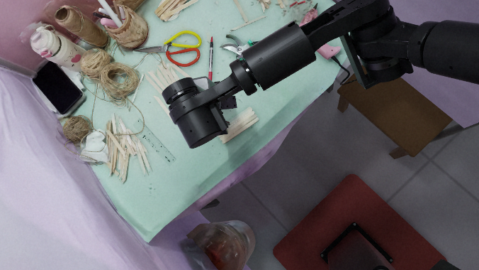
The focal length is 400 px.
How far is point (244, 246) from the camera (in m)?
1.365
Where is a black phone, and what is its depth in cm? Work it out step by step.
Pixel: (57, 77)
Edge pixels: (47, 97), (69, 77)
Apparent size = sqrt((69 - 47)^2 + (97 - 77)^2) = 30 px
Actual size: about 9.1 cm
Distance = focal length * actual size / apparent size = 400 * 9.1 / 30 = 121.3 cm
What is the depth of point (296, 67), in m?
0.610
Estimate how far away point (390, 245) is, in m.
1.532
